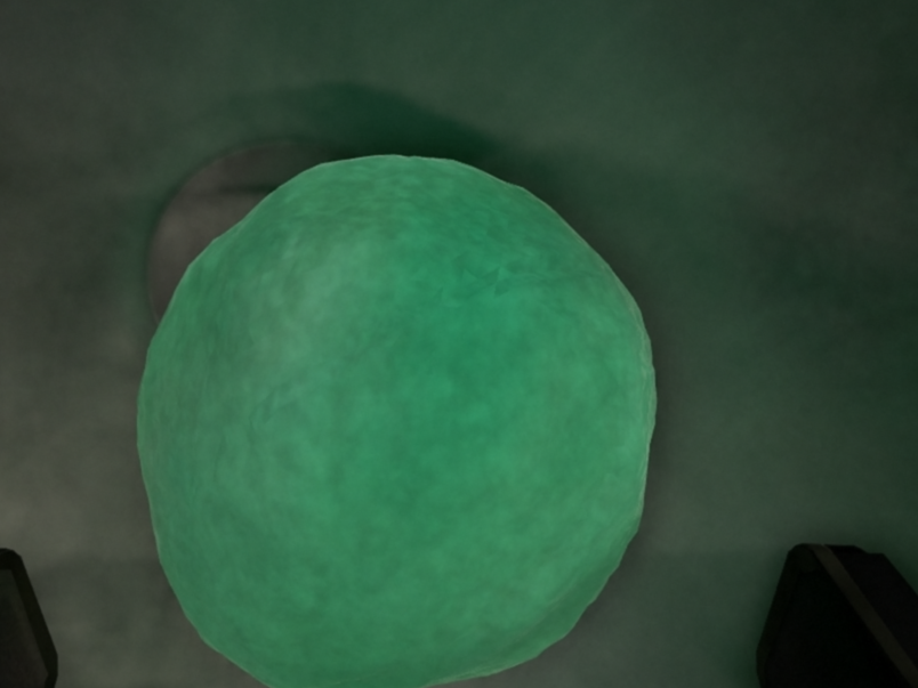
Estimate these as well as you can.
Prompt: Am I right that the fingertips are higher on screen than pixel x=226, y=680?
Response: Yes.

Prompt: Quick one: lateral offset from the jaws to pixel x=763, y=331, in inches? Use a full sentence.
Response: The left/right gap between the gripper fingers and pixel x=763, y=331 measures 1.8 in to the right.

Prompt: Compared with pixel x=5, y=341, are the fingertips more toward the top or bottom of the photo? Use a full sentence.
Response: The fingertips are nearer the bottom of the photo than pixel x=5, y=341.

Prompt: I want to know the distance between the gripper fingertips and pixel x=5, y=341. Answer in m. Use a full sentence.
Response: The Euclidean distance from the gripper fingertips to pixel x=5, y=341 is 0.070 m.

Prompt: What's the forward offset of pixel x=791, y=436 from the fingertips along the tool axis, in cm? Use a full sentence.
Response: The approach-axis offset between the TCP and pixel x=791, y=436 is 1.0 cm.

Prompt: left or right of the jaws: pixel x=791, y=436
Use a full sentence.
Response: To center on pixel x=791, y=436, the arm must translate right.

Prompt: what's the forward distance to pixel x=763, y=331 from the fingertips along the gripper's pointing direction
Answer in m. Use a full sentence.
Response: The approach-axis offset between the TCP and pixel x=763, y=331 is 0.017 m.

